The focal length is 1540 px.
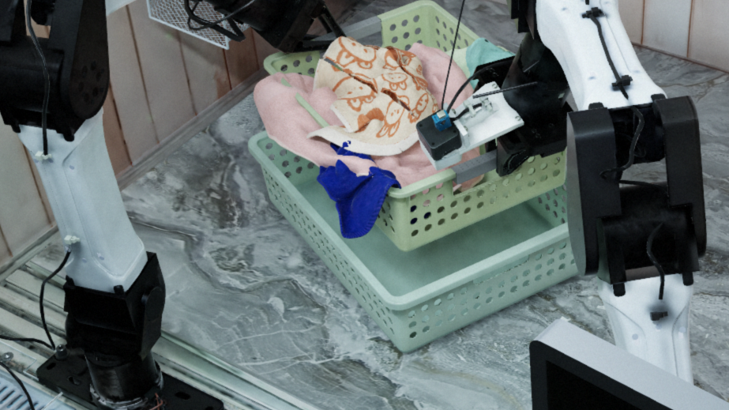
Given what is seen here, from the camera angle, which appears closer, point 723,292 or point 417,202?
point 417,202

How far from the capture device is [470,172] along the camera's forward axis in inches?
57.13

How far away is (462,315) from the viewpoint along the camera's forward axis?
1539 millimetres

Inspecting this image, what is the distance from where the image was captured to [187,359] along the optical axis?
5.219ft

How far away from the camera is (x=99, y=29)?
129.0 centimetres

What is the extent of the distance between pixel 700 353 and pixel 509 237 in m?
0.261

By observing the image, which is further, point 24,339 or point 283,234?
point 283,234

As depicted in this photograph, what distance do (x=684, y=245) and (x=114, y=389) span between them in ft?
2.037

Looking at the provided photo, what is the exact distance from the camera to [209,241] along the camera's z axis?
1709 mm

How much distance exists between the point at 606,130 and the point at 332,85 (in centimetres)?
53.9

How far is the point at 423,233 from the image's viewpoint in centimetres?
148.3

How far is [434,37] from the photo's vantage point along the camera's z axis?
1.708 meters

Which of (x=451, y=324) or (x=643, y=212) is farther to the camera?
(x=451, y=324)

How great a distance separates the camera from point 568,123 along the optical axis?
1103mm

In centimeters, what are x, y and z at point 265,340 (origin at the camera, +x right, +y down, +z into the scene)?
(-10.0, 13.8, 157.3)

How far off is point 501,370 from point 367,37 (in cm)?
64.1

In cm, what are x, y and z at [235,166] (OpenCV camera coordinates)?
(-15.1, -4.5, 181.4)
